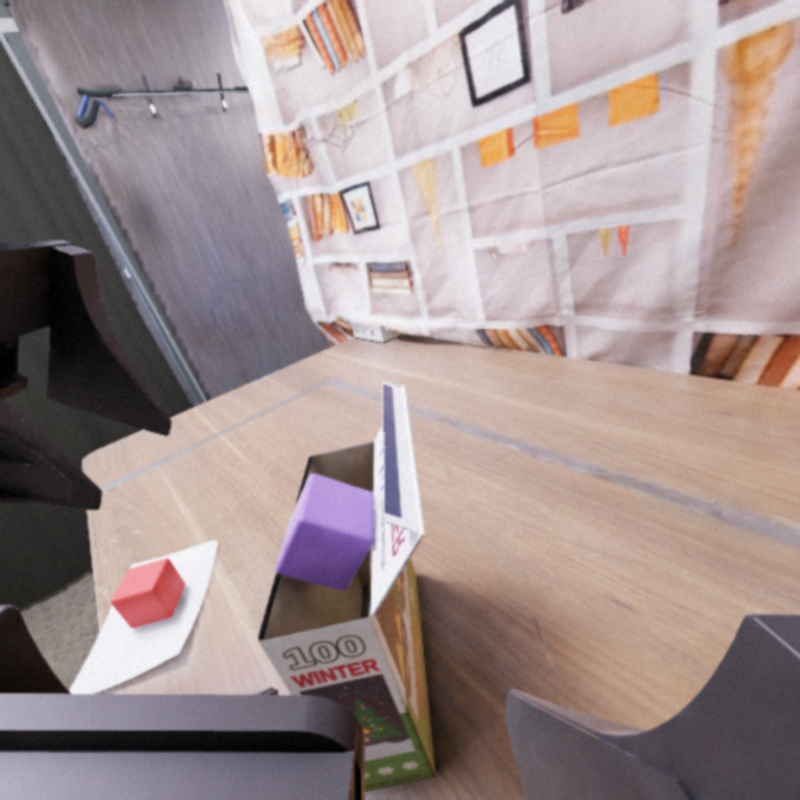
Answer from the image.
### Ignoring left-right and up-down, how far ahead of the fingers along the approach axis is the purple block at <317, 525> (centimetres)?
About 8.0 cm

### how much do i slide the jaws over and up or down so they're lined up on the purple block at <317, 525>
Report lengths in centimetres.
Left: 4.1 cm, up: 1.7 cm

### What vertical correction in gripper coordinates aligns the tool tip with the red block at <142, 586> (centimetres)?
Down: 13.5 cm

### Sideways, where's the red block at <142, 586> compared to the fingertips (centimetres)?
Left: 24.6 cm

